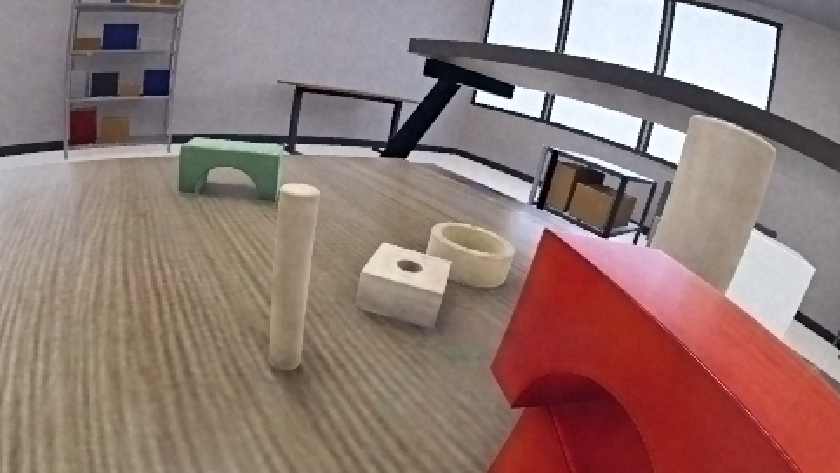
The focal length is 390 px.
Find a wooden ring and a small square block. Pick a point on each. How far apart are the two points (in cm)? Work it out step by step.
Wooden ring: at (473, 246), depth ≈ 19.7 cm
Small square block: at (409, 286), depth ≈ 12.9 cm
Gap in the image plane ≈ 4.3 cm
Depth gap = 19.7 − 12.9 = 6.8 cm
Distance = √(gap in the image plane² + depth gap²) = √(4.3² + 6.8²) = 8.0 cm
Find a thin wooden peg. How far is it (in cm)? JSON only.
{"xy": [289, 270], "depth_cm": 8.8}
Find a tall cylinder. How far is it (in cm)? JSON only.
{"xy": [736, 183], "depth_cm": 6.8}
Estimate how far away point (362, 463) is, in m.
0.08
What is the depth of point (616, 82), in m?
0.22
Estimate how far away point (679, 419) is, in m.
0.03
